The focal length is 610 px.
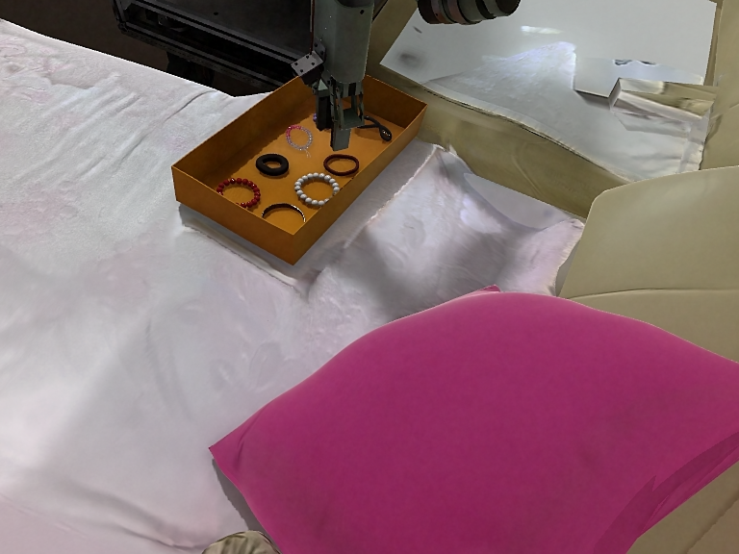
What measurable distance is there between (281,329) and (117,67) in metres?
0.578

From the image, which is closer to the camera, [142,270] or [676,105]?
[142,270]

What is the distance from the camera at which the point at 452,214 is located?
90.7 centimetres

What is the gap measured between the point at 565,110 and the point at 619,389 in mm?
669

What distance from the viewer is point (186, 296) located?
31.18 inches

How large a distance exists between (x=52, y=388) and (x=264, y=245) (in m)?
0.308

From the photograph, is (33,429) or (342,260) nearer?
(33,429)

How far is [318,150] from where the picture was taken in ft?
3.143

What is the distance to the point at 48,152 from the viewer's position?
2.998ft

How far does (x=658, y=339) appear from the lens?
1.774ft

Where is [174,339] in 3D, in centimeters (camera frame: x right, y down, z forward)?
(-24.5, 7.8, 76.5)

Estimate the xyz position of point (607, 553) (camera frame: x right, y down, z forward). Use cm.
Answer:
(16.8, 19.6, 43.1)

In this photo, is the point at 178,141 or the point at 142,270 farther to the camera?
the point at 178,141

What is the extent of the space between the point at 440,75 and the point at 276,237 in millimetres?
488

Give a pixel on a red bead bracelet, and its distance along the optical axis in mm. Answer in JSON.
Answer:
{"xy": [232, 182], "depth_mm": 881}

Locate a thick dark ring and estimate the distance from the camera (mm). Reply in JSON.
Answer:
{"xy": [275, 170], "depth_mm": 902}

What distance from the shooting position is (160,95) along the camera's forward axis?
996 mm

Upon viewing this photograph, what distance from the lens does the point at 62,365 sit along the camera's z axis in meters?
0.743

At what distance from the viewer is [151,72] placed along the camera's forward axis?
40.85 inches
